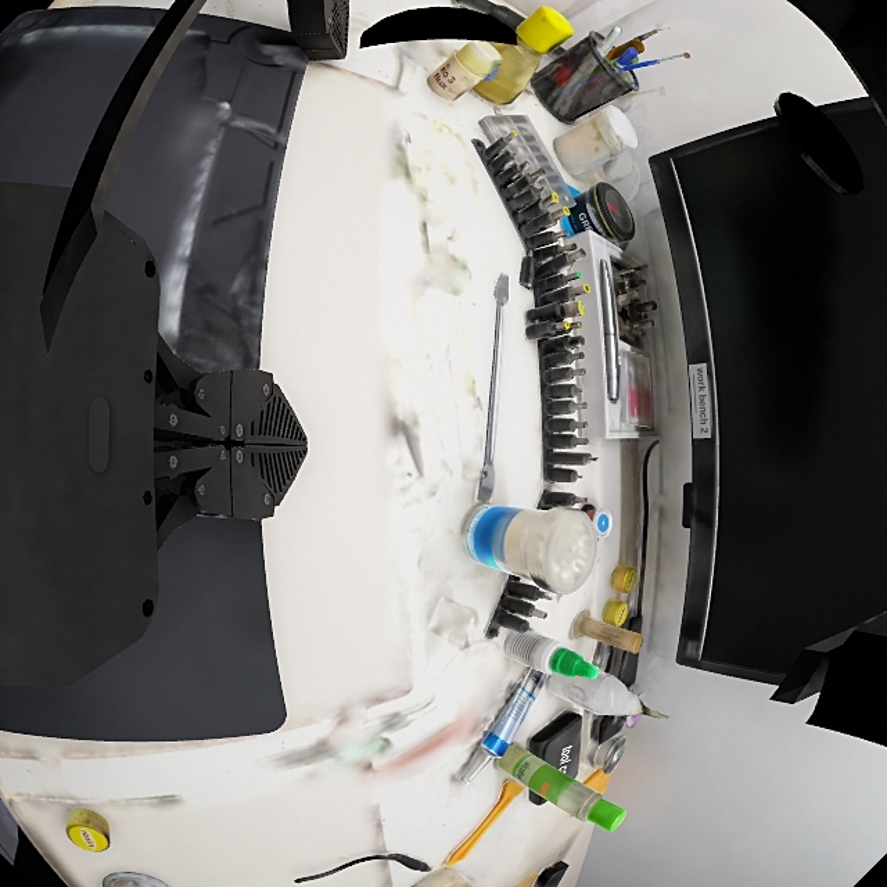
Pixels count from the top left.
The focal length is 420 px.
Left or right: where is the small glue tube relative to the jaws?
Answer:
right
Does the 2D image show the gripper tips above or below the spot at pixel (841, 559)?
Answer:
above
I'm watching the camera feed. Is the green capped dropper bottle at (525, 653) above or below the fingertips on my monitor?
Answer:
below
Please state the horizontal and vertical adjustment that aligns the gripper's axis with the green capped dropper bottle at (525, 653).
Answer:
right: 14.3 cm and down: 15.7 cm
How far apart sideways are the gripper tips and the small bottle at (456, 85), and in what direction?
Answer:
right: 9.2 cm
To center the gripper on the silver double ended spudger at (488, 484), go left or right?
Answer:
right
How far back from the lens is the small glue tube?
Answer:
~28.8 cm
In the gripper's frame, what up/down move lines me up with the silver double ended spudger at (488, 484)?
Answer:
down: 2.6 cm
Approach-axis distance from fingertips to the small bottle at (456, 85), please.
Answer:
~5.6 cm
